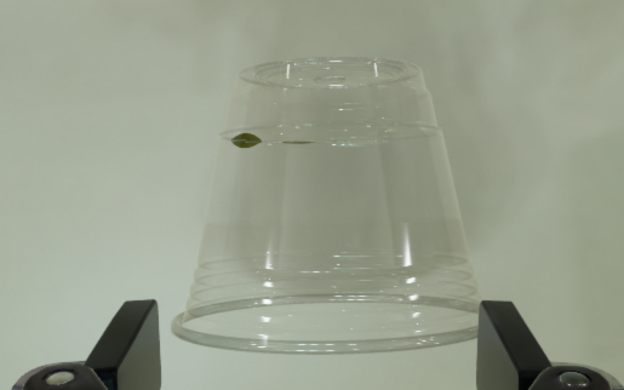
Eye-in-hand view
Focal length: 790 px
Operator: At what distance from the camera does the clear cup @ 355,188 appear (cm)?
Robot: 19.7
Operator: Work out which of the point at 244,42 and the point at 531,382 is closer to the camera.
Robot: point at 531,382
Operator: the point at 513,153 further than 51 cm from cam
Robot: no
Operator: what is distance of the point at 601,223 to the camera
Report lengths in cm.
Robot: 27.5
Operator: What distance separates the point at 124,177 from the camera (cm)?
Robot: 27.0
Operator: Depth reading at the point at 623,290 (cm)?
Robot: 28.1
